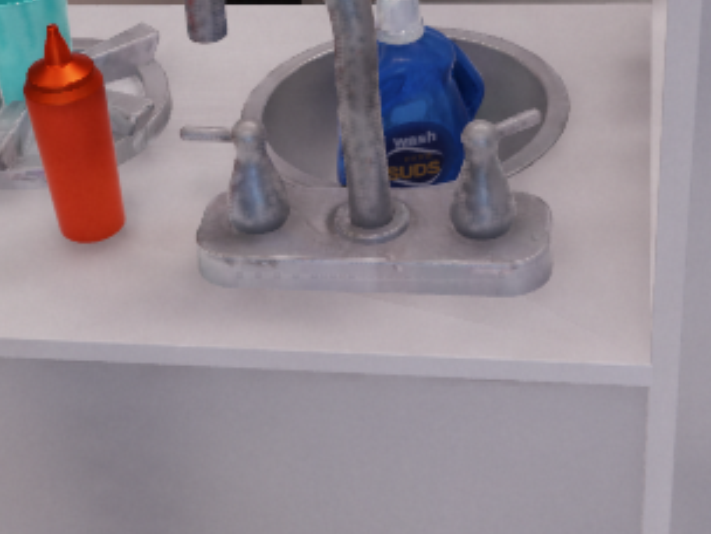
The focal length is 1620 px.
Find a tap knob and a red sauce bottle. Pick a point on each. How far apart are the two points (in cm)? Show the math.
Tap knob: at (251, 174), depth ~ 70.8 cm
Red sauce bottle: at (83, 153), depth ~ 72.5 cm
Difference across the image ~ 7.6 cm
Depth difference = 72.5 - 70.8 = 1.7 cm
Distance = sqrt(difference across the image**2 + depth difference**2) = sqrt(7.6**2 + 1.7**2) = 7.8 cm
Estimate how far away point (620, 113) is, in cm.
80.0
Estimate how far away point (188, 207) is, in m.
0.775
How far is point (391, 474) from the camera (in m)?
0.727
